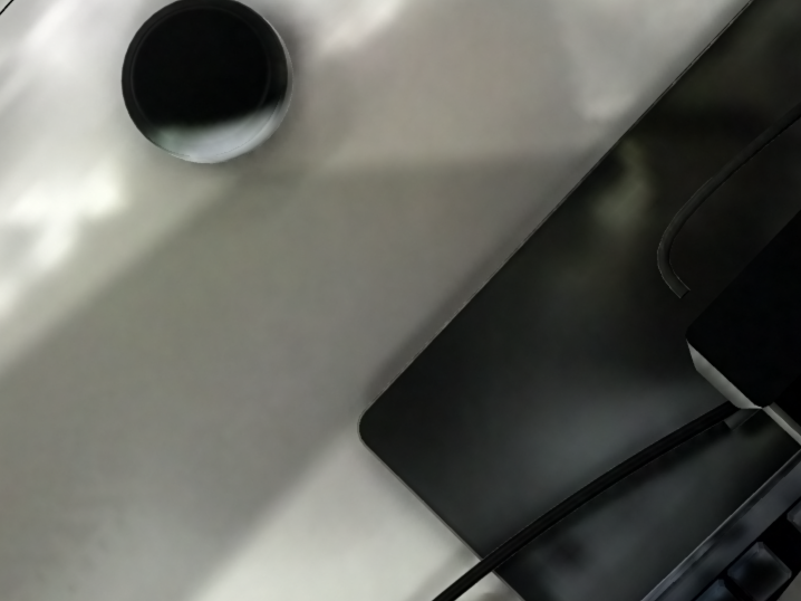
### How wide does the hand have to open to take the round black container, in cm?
about 6.5 centimeters

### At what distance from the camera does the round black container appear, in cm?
about 67.7 centimeters

